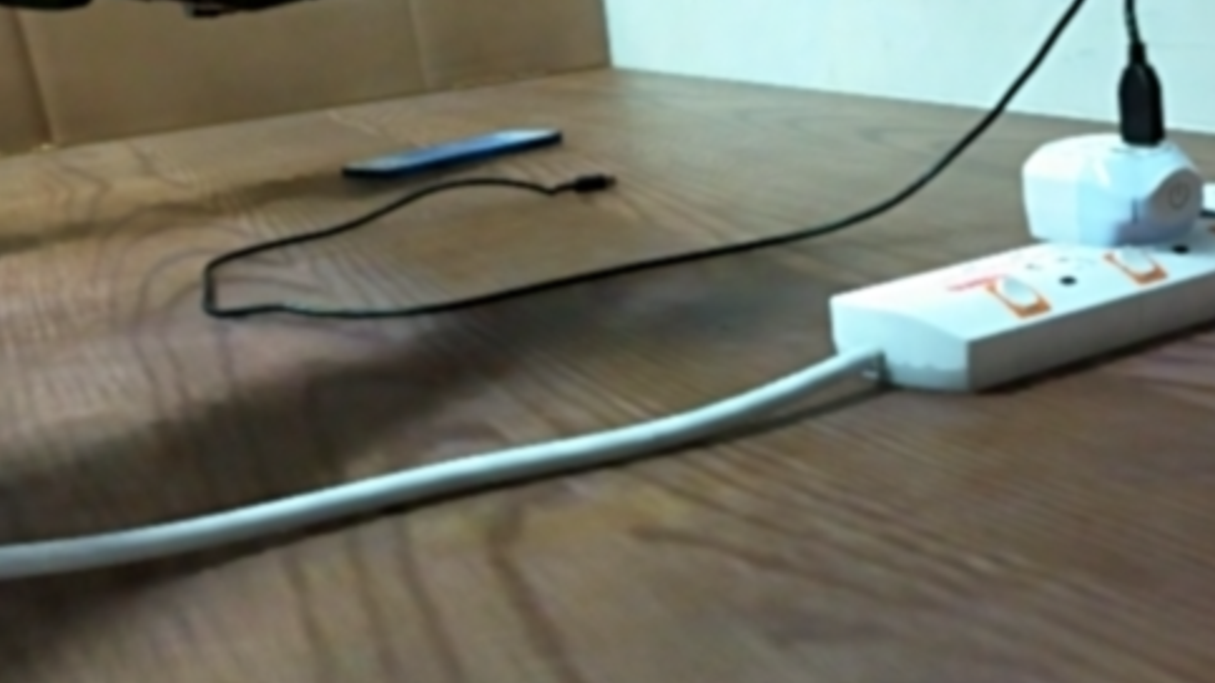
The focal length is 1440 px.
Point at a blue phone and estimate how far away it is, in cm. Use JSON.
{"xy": [390, 166], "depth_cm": 102.4}
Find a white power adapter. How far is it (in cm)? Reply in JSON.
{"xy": [1070, 207], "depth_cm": 53.4}
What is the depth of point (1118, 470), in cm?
40.2
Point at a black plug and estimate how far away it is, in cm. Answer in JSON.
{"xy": [1150, 114], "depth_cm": 52.2}
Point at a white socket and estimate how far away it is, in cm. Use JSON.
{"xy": [1043, 302], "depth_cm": 48.5}
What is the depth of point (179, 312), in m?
0.699
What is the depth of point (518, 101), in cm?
143.3
